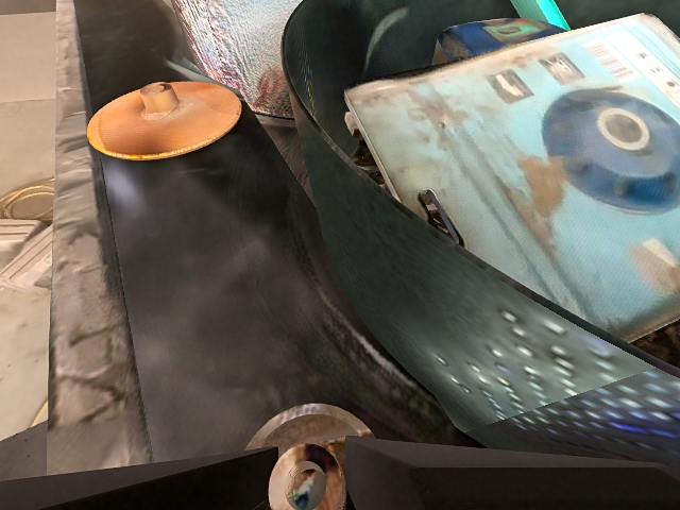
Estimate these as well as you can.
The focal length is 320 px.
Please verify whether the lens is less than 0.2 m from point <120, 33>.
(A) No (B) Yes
A
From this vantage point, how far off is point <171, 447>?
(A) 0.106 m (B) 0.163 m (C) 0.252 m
A
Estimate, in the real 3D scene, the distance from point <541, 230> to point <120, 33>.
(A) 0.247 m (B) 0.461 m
B
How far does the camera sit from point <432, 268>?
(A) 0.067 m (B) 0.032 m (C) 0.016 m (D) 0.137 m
A
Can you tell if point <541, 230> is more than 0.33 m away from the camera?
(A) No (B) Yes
A
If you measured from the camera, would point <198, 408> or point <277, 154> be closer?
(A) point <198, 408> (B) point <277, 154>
A
